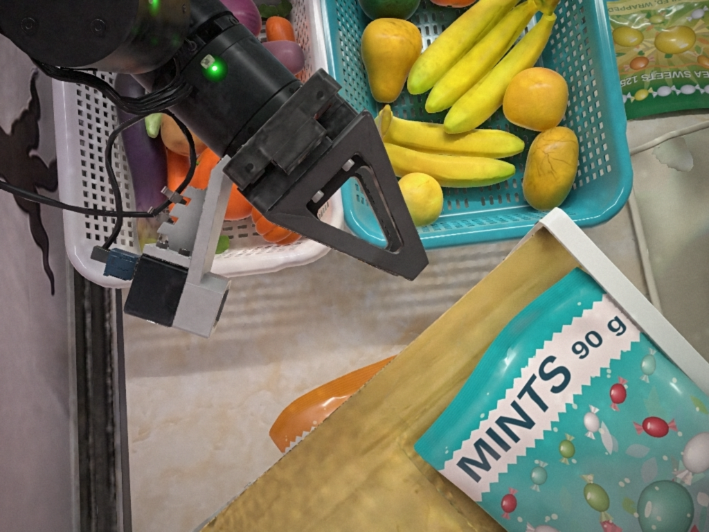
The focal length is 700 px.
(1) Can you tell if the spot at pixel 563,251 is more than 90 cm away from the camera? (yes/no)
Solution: No.
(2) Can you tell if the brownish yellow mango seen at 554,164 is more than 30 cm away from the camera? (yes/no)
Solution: Yes.
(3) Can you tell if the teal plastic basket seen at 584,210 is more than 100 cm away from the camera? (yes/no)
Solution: No.
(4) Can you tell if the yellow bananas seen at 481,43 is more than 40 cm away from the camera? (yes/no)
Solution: Yes.
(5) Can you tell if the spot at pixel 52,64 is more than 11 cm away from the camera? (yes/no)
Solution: Yes.
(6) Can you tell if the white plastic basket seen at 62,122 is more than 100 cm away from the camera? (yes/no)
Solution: No.
